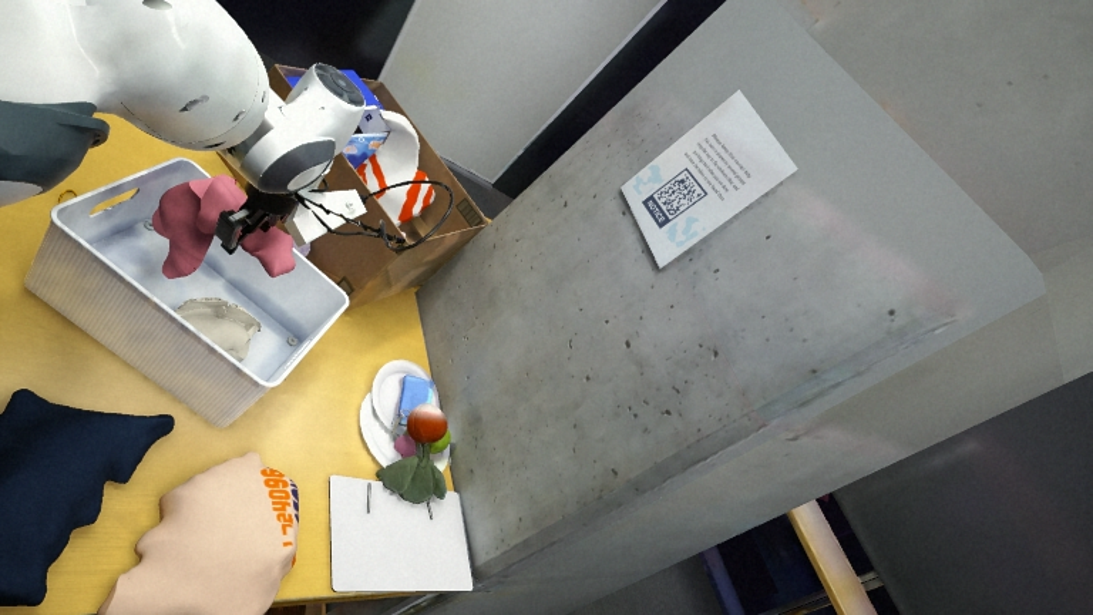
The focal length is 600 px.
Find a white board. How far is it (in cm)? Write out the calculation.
Location: (369, 545)
Edge pixels: (400, 497), (400, 592)
Size in pixels = 592 - 497 = 95 px
Actual size ≈ 17.4 cm
Depth = focal length · actual size / size in pixels = 600 · 17.4 / 95 = 109.9 cm
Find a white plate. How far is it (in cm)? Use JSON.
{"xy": [386, 397], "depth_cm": 127.1}
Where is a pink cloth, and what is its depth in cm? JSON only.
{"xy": [189, 225], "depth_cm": 91.3}
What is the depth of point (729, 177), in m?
1.041
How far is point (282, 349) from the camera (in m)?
1.160
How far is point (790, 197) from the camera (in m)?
0.961
